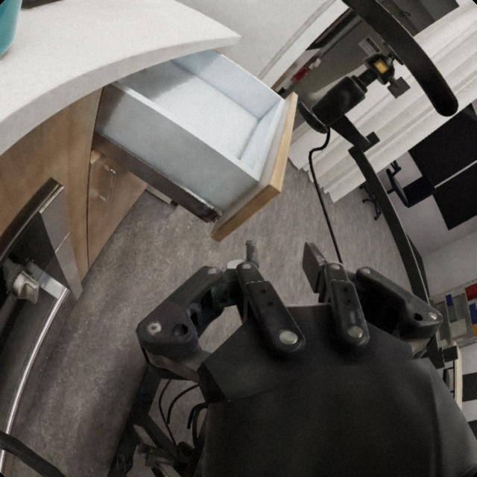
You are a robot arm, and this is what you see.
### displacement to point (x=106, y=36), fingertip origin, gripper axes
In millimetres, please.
Left: 179 millimeters / up: 225 millimeters / forward: 70 millimeters

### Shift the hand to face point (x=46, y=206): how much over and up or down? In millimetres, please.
Left: 242 millimeters / up: 36 millimeters

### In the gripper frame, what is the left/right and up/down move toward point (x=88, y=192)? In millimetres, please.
Left: 313 millimeters / up: 18 millimeters

